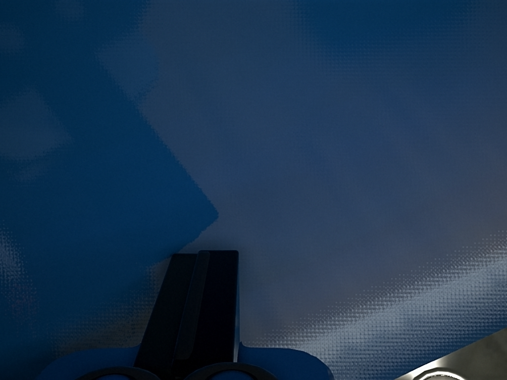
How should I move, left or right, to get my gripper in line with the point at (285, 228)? Should be right.
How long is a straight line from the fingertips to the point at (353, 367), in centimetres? 10.2 cm, roughly.
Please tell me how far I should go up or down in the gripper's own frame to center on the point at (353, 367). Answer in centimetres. It's 6.0 cm down in the gripper's frame.
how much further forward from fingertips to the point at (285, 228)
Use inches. The point at (285, 228): 0.4 in.
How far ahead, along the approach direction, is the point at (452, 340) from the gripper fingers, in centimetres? The point at (452, 340) is 9.8 cm ahead.
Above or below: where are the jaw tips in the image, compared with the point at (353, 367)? In the image, the jaw tips are above the point at (353, 367).
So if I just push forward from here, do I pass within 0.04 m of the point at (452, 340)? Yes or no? No
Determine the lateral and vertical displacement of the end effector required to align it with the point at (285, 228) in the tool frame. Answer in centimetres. Go 1.4 cm right and 1.1 cm up.
